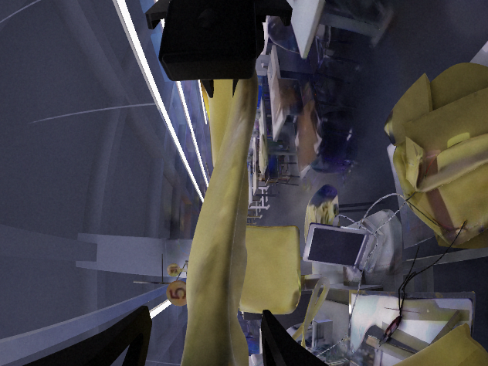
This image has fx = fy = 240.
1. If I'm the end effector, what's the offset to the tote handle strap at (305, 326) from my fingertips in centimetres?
Right 12.6 cm, down 18.7 cm and forward 15.0 cm.
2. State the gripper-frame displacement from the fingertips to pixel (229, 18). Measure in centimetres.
Right 1.3 cm, up 14.2 cm and forward 1.6 cm.
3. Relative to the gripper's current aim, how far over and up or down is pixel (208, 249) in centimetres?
Right 0.3 cm and up 3.7 cm.
